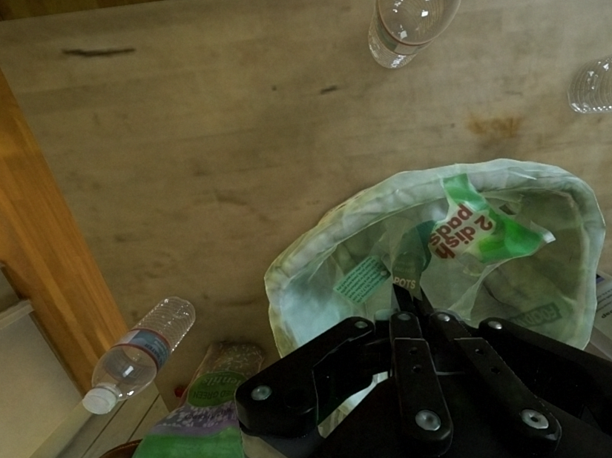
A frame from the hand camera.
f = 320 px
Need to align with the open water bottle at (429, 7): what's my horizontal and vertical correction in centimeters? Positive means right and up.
2.8, 17.1

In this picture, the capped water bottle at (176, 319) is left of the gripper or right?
left

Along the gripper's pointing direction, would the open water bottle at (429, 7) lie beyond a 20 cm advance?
No.

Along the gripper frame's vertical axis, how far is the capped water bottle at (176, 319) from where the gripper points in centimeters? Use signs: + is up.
-14.5

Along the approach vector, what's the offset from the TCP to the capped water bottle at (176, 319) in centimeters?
24.2

